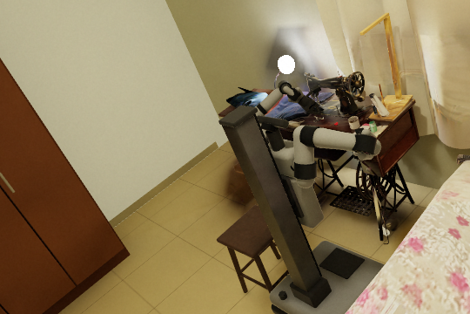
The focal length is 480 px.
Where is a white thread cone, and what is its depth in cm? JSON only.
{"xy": [385, 113], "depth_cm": 243.4}
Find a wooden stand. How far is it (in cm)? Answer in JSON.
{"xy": [396, 100], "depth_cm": 254.6}
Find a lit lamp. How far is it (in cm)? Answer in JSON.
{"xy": [289, 63], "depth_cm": 308.1}
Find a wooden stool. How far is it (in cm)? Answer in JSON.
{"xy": [255, 228], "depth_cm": 261.0}
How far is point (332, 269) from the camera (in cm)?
246.2
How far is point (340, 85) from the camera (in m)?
2.57
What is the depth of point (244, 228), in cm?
264.6
